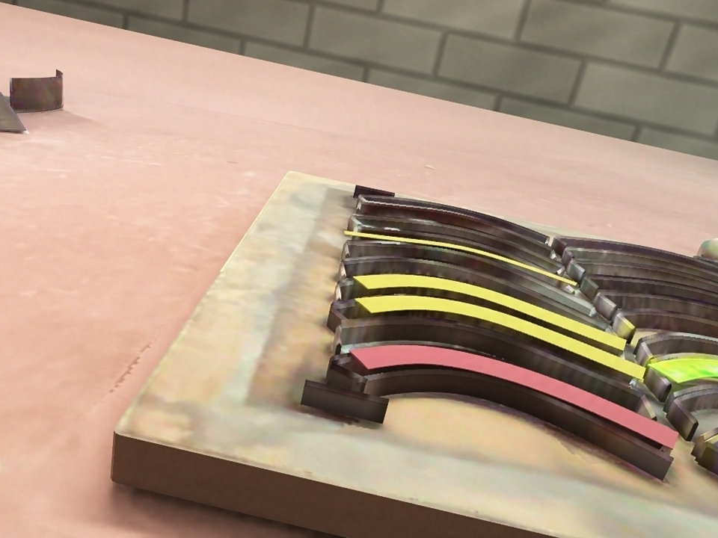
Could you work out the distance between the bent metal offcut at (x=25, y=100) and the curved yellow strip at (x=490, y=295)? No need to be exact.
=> 32 centimeters
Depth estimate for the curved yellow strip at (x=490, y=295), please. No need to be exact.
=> 21 centimeters
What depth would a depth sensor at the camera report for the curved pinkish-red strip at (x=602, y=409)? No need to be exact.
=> 16 centimeters
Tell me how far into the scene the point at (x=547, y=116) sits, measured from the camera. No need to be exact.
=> 115 centimeters
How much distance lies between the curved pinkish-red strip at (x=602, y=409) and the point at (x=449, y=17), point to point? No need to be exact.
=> 107 centimeters
